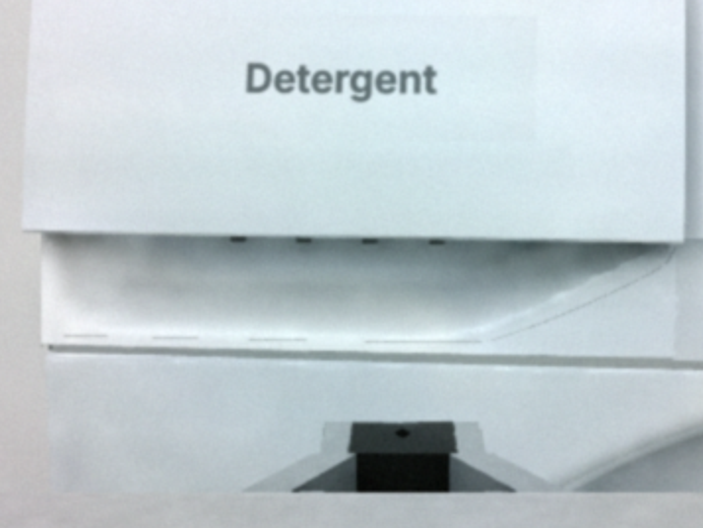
Pixel (548, 99) is at a depth of thirty centimetres.
Looking through the camera, pixel (296, 50) is about thirty-one centimetres away.
Between pixel (97, 418) and pixel (8, 337), the one that comes first in depth is pixel (97, 418).
From the viewpoint of this photo, pixel (134, 186) is thirty-two centimetres away.
The z-distance from the camera to pixel (388, 184) is thirty-one centimetres.
The distance from the camera to pixel (398, 351) is thirty-two centimetres.
